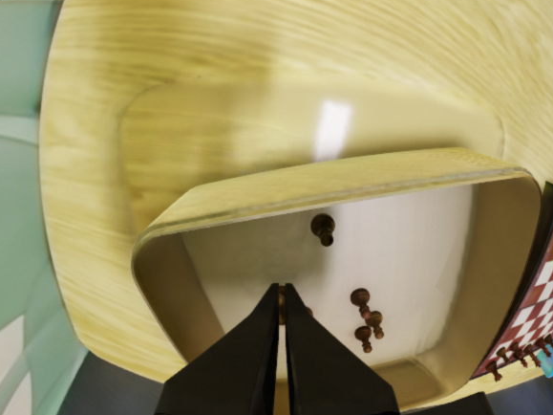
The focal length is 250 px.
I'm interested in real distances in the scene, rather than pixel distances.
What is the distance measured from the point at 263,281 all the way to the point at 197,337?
5.3 cm

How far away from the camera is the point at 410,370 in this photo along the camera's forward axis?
6.55 inches

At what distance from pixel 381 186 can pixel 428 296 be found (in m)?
0.130

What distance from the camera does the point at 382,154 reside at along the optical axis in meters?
0.119

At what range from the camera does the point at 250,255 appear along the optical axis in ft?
0.471

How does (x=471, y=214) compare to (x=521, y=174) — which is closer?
(x=521, y=174)

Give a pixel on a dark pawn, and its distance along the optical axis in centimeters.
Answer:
(320, 229), 12.6 centimeters

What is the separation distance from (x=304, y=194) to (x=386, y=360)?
0.633ft

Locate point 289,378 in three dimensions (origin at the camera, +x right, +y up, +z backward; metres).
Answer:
(0.005, -0.065, -0.082)

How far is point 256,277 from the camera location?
149mm

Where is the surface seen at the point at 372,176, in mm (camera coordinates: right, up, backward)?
(34, 11, -86)

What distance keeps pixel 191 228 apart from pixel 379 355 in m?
0.193

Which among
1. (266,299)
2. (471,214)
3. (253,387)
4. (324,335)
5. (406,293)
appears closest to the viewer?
(253,387)

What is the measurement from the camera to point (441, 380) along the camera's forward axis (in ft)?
0.476

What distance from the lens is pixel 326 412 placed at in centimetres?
3.4

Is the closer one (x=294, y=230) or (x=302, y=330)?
(x=302, y=330)

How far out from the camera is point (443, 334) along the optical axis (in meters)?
0.170

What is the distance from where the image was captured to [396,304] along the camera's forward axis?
15.6 centimetres
